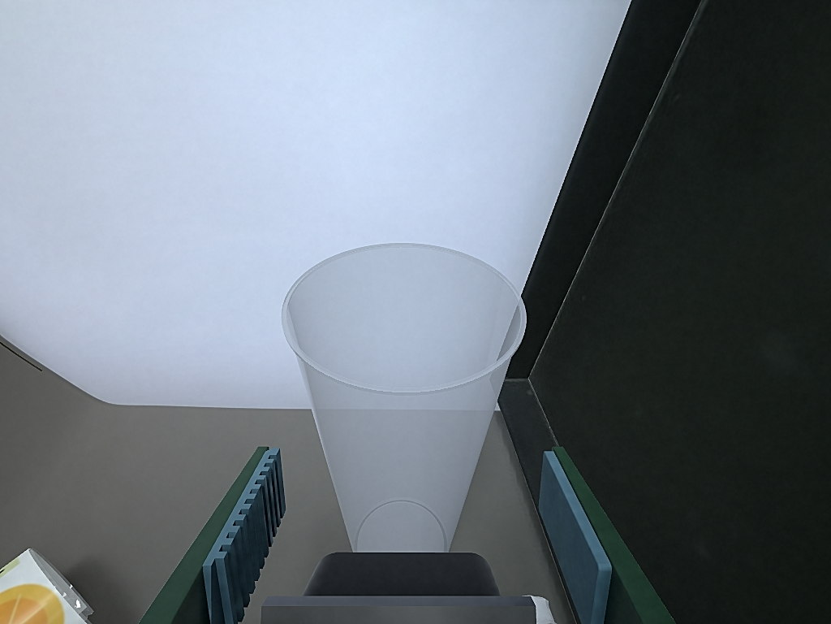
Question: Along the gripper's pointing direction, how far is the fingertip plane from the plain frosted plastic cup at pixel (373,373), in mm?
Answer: 73 mm

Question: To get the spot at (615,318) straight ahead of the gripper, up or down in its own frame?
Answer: up

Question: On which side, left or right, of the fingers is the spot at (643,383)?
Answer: right

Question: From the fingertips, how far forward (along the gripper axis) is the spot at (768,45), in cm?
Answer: 5.3 cm

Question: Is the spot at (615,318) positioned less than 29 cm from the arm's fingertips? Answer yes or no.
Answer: yes

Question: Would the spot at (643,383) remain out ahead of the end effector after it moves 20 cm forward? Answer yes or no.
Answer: no

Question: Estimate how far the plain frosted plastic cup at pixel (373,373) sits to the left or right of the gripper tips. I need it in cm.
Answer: left: 1.9 cm

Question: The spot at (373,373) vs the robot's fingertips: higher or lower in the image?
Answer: higher

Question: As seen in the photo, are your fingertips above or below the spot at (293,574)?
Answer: above

